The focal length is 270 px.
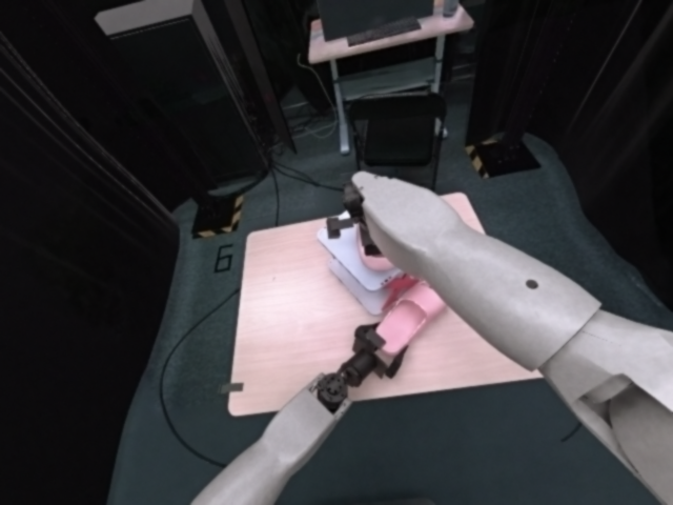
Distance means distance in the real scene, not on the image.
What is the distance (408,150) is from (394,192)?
3.553ft

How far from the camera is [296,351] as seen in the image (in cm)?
76.3

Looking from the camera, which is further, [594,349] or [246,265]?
[246,265]

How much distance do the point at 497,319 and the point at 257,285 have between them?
2.493ft

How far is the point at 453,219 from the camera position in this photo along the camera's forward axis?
0.345m

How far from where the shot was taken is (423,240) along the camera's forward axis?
13.34 inches

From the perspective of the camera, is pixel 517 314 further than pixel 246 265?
No

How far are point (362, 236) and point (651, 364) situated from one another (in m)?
0.429

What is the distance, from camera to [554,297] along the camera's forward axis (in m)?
0.255

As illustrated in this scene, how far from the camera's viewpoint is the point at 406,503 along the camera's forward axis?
907mm

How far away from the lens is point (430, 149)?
4.363 ft

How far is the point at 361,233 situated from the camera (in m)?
0.578

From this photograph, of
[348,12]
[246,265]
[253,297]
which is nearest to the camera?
[253,297]

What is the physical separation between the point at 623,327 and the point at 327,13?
5.918ft

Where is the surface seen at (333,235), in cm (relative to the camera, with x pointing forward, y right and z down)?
(58.2, -0.6, -3.7)

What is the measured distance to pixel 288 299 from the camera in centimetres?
85.6

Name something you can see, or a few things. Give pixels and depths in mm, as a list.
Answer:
- folding chair [410,136]: 1411 mm

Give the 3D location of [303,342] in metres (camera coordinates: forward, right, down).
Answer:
(0.774, -0.094, 0.254)
